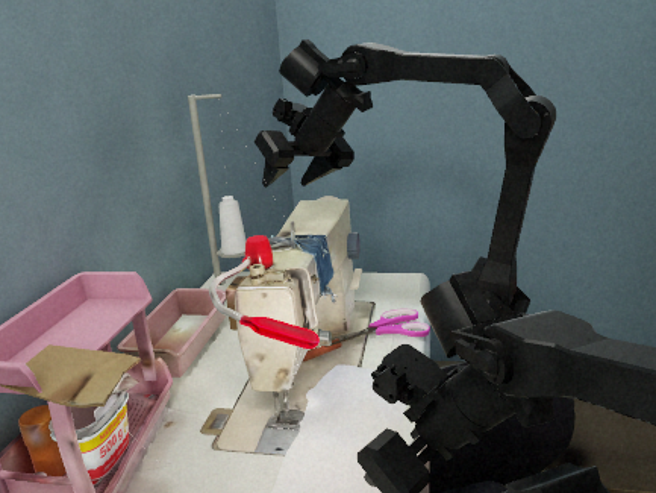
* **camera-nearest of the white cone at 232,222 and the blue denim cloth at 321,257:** blue denim cloth
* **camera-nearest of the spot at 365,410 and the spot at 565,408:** spot at 365,410
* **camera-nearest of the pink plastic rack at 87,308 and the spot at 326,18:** pink plastic rack at 87,308
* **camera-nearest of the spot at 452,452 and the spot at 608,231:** spot at 452,452
